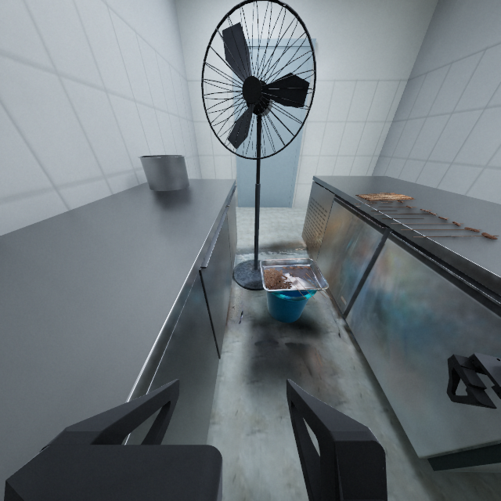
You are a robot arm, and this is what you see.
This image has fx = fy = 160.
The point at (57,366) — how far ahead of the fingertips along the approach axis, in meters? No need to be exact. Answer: 0.11m
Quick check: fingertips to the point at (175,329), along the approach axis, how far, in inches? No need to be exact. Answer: 8in
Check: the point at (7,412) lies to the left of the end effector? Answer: yes
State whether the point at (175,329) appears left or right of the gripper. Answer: left
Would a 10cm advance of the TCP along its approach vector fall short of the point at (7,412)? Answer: no
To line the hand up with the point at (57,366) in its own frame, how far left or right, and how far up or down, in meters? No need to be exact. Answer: 0.27m to the left and 0.05m down
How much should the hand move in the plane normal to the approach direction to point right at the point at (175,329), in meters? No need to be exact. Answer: 0.14m to the left and 0.04m down
